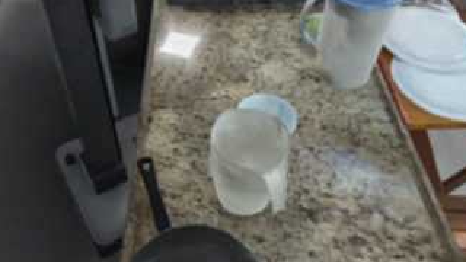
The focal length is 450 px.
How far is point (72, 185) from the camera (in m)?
1.70
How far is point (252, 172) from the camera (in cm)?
71.6
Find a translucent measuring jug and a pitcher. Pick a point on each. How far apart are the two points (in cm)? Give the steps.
Translucent measuring jug: pixel (262, 166), depth ≈ 85.6 cm
Pitcher: pixel (337, 51), depth ≈ 100.9 cm
Offset in the image plane ≈ 28.6 cm
Depth offset = 100.9 − 85.6 = 15.3 cm
Distance = √(offset in the image plane² + depth offset²) = √(28.6² + 15.3²) = 32.4 cm
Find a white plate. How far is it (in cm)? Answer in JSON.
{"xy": [430, 28], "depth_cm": 121.7}
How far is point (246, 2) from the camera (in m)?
1.32
